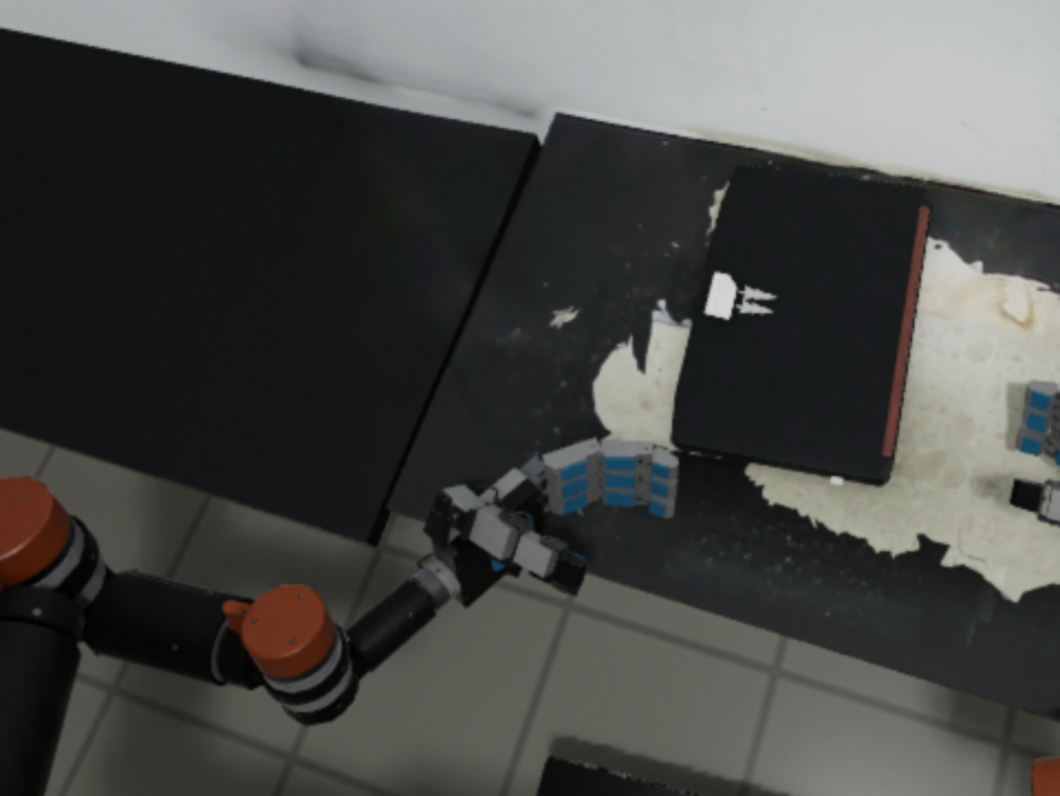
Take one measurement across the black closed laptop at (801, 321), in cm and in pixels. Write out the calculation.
Physical size: about 26.6 cm
Opposite edges: (696, 306), (911, 338)
Size in the image = sqrt((911 - 696)^2 + (338 - 306)^2) = 217 px
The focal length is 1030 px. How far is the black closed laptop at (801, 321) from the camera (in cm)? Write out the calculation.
Depth = focal length * physical size / size in the image = 1030 * 26.6 / 217 = 126.3 cm
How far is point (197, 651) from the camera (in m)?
0.89
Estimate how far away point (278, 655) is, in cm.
83.9
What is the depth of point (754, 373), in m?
1.24
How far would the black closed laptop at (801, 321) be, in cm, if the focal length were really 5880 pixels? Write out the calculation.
Depth = focal length * physical size / size in the image = 5880 * 26.6 / 217 = 720.8 cm
